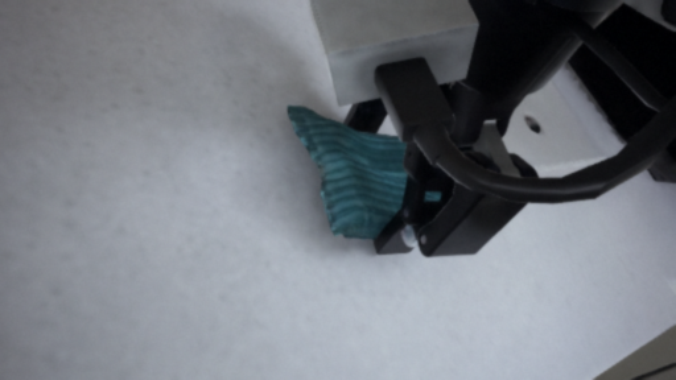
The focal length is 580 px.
[INFO] farther from viewpoint point 580,126 vs point 198,210: Point 580,126.
[INFO] point 395,378 depth: 28 cm.
[INFO] point 432,124 distance from lens: 13 cm.
[INFO] point 95,239 z-depth: 23 cm.
[INFO] point 411,1 depth from viewpoint: 14 cm.
[INFO] point 165,267 camera depth: 24 cm.
